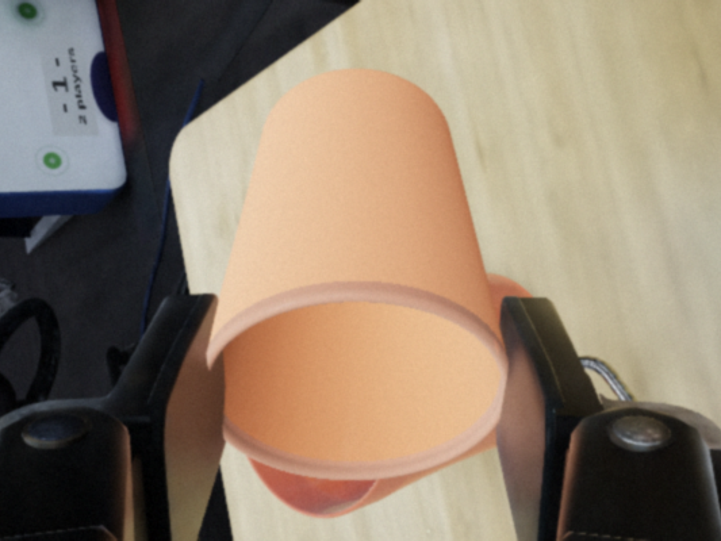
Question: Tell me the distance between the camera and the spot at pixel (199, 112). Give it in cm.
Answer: 179.2 centimetres

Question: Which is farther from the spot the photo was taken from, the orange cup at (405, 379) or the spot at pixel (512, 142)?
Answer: the spot at pixel (512, 142)

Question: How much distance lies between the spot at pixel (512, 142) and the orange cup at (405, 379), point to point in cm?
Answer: 18.7 centimetres

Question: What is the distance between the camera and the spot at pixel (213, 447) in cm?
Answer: 12.2 centimetres

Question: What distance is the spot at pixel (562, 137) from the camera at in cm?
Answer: 30.4 centimetres

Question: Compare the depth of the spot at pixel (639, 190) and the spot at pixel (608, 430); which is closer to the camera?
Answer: the spot at pixel (608, 430)

